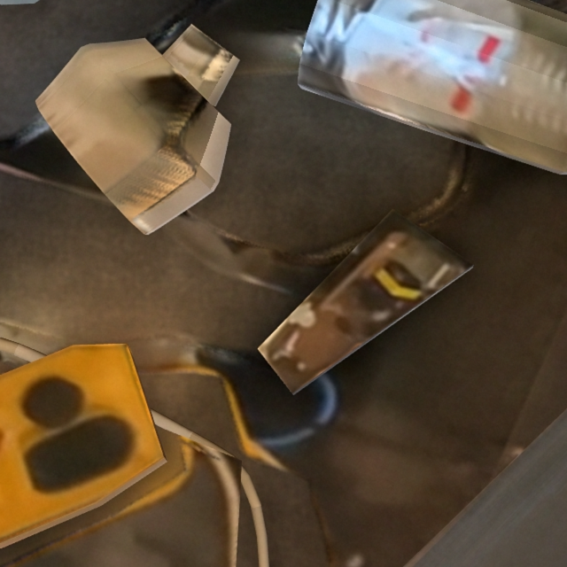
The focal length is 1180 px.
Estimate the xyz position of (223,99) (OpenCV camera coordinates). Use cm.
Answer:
(-2.5, -7.6, 49.0)

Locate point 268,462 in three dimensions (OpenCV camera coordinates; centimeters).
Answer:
(-0.6, 6.9, 45.8)

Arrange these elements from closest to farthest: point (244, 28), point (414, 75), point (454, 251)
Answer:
point (414, 75)
point (454, 251)
point (244, 28)

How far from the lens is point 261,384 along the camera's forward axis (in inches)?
18.29

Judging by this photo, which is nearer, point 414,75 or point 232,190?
point 414,75

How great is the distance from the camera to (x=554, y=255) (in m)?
0.467

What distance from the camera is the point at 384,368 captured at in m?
0.462

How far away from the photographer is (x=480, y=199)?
47.4 centimetres

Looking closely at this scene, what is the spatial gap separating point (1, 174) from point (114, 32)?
7.7 centimetres

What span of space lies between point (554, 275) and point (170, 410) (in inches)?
6.31

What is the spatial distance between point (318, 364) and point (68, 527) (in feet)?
0.368

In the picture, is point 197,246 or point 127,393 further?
point 197,246

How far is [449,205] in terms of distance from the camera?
474 mm

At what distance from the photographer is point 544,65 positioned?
0.424 metres

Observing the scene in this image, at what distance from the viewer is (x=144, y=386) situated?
1.534ft

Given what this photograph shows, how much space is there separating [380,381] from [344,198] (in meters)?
0.075

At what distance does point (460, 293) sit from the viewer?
0.466 meters

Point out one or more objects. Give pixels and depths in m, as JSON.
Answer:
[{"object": "small dark board", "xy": [399, 272], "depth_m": 0.463}]
